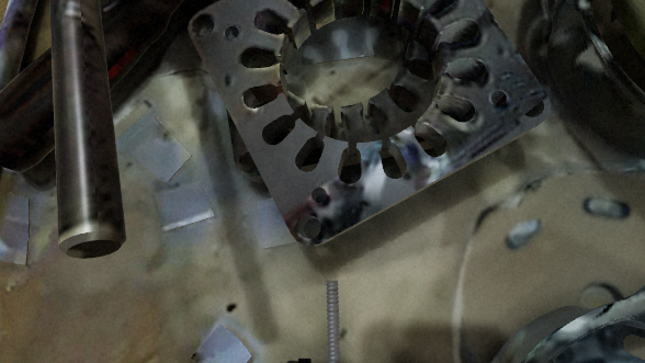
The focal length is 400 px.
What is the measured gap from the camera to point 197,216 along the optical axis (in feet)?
0.417

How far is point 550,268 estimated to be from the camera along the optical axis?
11.7cm

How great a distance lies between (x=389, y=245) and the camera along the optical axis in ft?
0.399

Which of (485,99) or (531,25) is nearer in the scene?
(485,99)

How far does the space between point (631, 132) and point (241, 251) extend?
118 mm

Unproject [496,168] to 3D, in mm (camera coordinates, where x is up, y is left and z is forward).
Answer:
(4, -54, 123)

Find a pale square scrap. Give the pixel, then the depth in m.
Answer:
(212,355), 0.120 m

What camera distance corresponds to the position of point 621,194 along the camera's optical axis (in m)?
0.118

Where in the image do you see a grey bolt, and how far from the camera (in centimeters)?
[334, 305], 11.6 centimeters

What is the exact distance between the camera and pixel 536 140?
4.84 inches

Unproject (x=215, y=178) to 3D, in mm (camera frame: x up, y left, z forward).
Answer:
(1, 35, 130)

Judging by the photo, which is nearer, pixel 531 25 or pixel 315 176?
pixel 315 176

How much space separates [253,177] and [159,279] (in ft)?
0.149

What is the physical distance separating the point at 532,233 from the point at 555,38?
0.060m

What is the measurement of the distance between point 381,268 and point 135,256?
7.8 cm

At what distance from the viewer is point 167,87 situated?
0.136m

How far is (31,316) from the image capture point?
0.417 feet

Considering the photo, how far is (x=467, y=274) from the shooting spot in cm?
11.8

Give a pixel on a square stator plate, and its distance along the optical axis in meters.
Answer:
(262, 9), 0.112 meters
